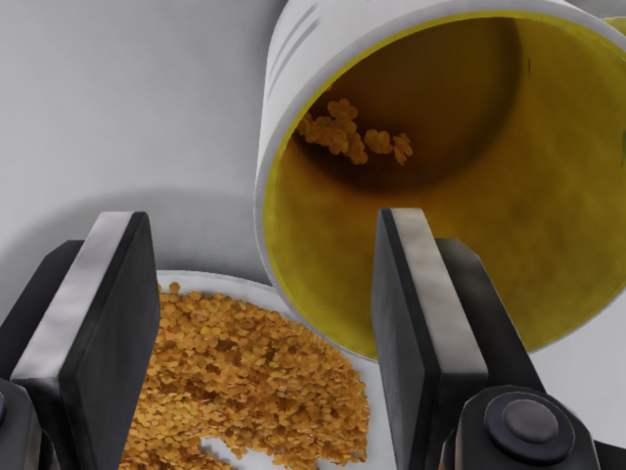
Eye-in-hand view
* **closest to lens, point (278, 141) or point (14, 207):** point (278, 141)
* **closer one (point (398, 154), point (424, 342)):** point (424, 342)
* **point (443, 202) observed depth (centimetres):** 20
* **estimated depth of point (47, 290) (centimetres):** 8
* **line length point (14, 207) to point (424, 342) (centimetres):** 20
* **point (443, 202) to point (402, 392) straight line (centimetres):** 13
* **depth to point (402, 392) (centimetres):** 8
